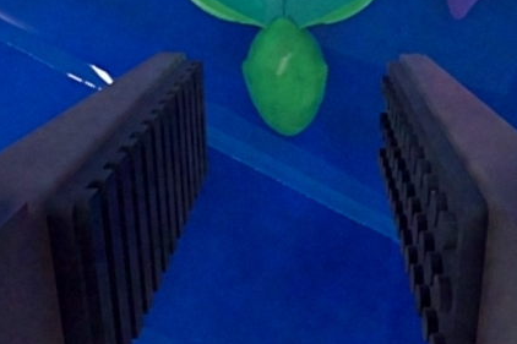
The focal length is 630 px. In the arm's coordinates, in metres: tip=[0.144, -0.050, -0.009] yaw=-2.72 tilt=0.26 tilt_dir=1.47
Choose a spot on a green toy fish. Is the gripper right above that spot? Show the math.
Green toy fish: pixel (270, 70)
Spot straight below the gripper: (317, 44)
Error right in the image ≈ -0.008 m
Error up in the image ≈ -0.003 m
Image right, in the arm's axes = (cos(yaw), sin(yaw)) = (cos(-2.72), sin(-2.72)) = (-0.912, -0.409)
Image up, in the arm's axes = (-sin(yaw), cos(yaw)) = (0.409, -0.912)
Move = error right * image right + error up * image up = -0.008 * (-0.912, -0.409) + (-0.003) * (0.409, -0.912) = (0.006, 0.006) m
Goal = tip + move = (0.144, -0.050) + (0.006, 0.006) = (0.150, -0.044) m
Length of the move = sqrt(0.006^2 + 0.006^2) = 0.008 m
Lined up (within 0.02 m)? 0.008 < 0.02, so yes
